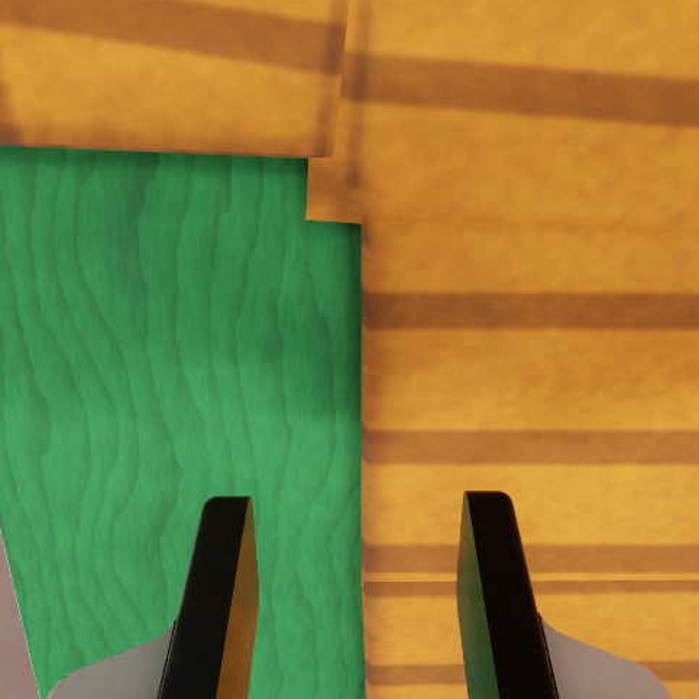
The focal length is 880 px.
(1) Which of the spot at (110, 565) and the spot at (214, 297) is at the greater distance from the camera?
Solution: The spot at (110, 565).
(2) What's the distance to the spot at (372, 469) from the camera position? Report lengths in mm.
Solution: Roughly 151 millimetres.
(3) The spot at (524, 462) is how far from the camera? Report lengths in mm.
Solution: Roughly 150 millimetres.
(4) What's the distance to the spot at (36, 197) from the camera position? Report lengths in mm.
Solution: Roughly 131 millimetres.
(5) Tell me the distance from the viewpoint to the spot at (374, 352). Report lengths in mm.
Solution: Roughly 139 millimetres.
